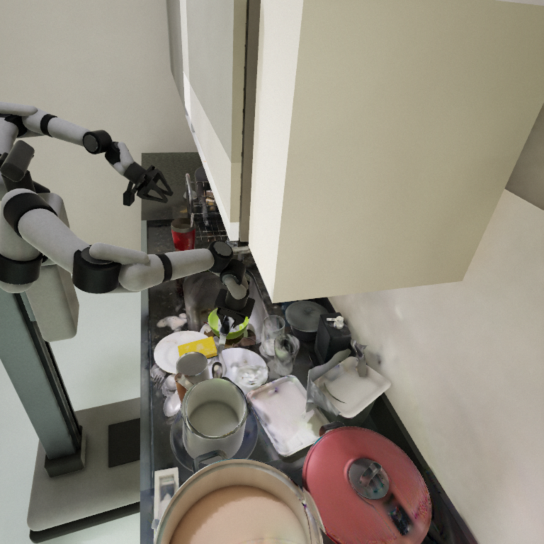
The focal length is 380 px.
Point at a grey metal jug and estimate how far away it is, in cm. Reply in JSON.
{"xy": [217, 401], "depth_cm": 99.2}
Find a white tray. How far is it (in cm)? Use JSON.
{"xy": [343, 383], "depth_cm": 98.0}
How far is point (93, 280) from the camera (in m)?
0.731
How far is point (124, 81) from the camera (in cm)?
227.3
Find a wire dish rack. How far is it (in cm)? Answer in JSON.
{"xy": [191, 203], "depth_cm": 154.0}
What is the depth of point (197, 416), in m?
0.960
